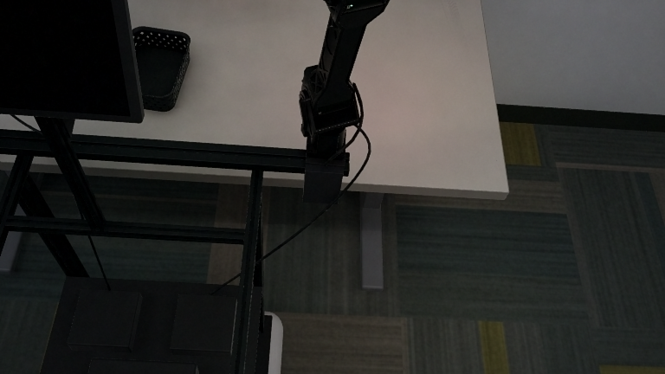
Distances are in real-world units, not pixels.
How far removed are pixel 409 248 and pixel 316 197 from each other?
3.280 ft

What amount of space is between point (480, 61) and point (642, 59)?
0.912 m

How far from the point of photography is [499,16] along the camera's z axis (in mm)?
1976

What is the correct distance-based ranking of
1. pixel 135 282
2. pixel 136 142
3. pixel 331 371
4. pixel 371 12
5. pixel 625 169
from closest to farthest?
pixel 371 12 < pixel 136 142 < pixel 135 282 < pixel 331 371 < pixel 625 169

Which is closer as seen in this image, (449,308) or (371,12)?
(371,12)

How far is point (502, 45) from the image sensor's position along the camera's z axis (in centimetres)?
208.0

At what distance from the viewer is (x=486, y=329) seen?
6.425 ft

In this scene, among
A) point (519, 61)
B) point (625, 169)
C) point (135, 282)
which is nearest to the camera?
point (135, 282)

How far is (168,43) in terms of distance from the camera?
4.858 feet

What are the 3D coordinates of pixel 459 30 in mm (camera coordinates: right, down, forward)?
(321, -396, 1588)

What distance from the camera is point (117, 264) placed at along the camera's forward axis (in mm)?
1970

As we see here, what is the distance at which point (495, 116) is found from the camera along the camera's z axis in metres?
1.446

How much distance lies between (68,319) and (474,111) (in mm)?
992

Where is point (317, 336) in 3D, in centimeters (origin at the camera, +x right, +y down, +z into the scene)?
(-4.6, 45.3, 190.1)

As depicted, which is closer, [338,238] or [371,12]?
[371,12]

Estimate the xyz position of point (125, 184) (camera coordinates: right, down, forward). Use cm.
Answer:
(-70.0, -0.7, 212.6)

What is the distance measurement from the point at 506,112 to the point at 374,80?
1.056 meters

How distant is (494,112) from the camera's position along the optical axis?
57.21 inches

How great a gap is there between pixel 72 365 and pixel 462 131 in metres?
0.958

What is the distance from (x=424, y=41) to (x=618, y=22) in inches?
32.29

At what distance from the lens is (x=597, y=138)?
2410mm

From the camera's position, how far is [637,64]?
214.6cm
